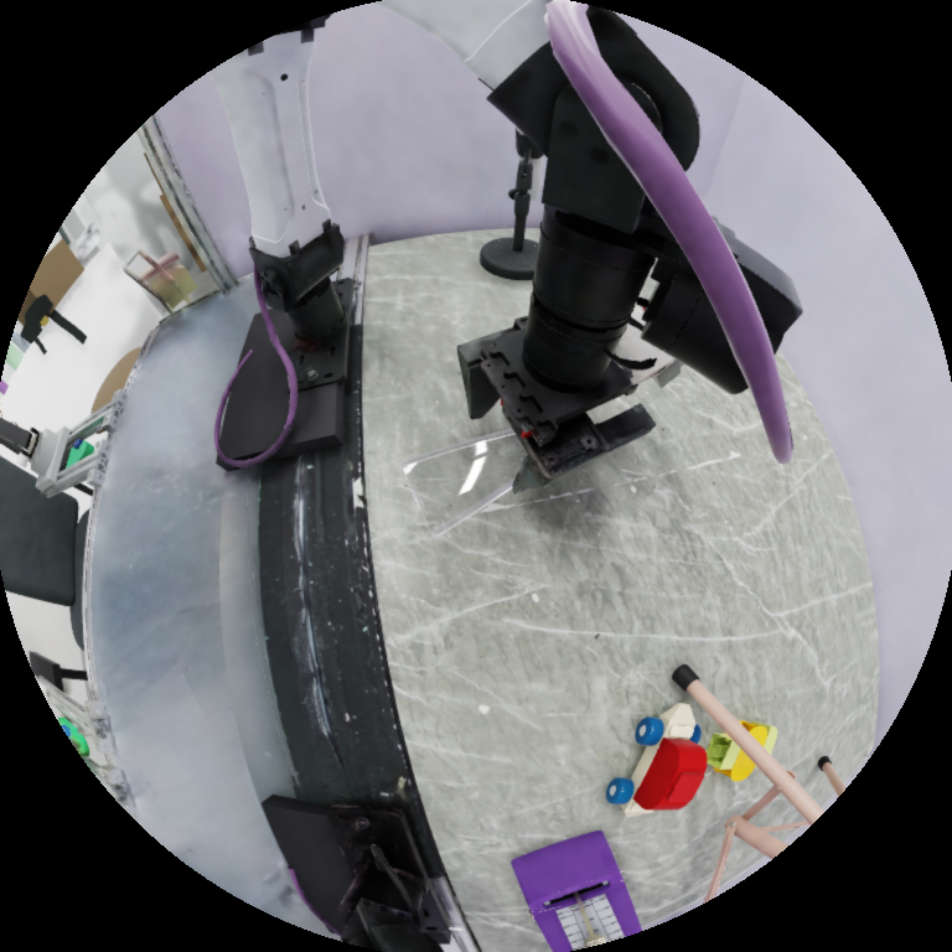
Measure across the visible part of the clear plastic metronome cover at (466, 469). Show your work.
Real size ≈ 6.4 cm
Opposite edges: (454, 443), (485, 506)
Size in pixels = sqrt((485 - 454)^2 + (506 - 443)^2) = 70 px
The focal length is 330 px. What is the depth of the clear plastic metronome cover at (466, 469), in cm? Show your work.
Distance = focal length * real size / size in pixels = 330 * 6.4 / 70 = 30.2 cm
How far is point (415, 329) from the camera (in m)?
0.385
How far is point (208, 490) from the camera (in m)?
0.303
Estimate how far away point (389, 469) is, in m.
0.313
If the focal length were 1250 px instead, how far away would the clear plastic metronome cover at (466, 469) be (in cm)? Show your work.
Distance = focal length * real size / size in pixels = 1250 * 6.4 / 70 = 114.3 cm
